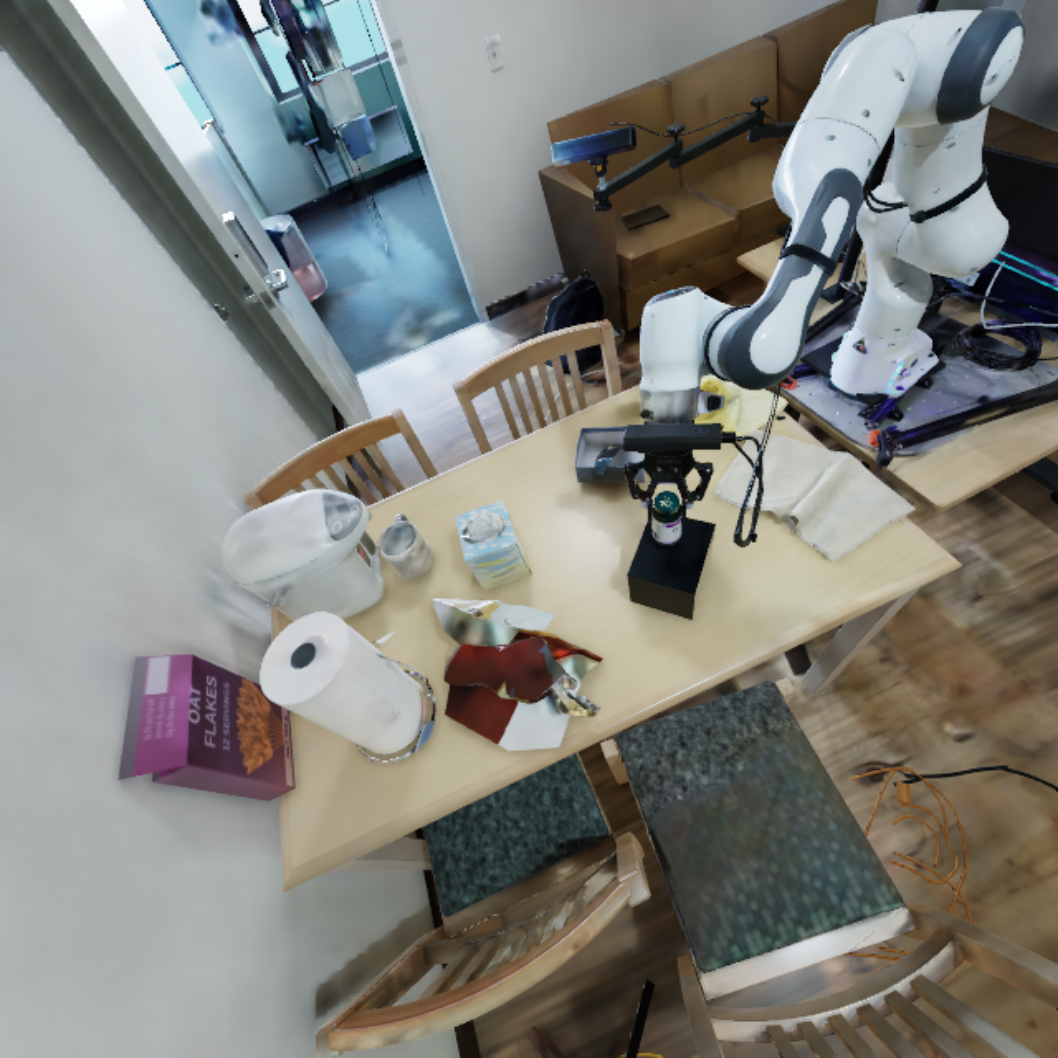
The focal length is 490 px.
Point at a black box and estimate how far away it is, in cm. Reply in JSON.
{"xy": [681, 571], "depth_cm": 85.3}
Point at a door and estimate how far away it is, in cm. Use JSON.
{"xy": [242, 243], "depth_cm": 157.8}
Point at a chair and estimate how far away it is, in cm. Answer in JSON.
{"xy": [526, 827], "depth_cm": 103.8}
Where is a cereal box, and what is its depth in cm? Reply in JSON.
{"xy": [204, 734], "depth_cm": 75.1}
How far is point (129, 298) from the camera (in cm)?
121.0
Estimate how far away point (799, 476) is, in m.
1.026
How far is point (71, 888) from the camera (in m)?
0.551
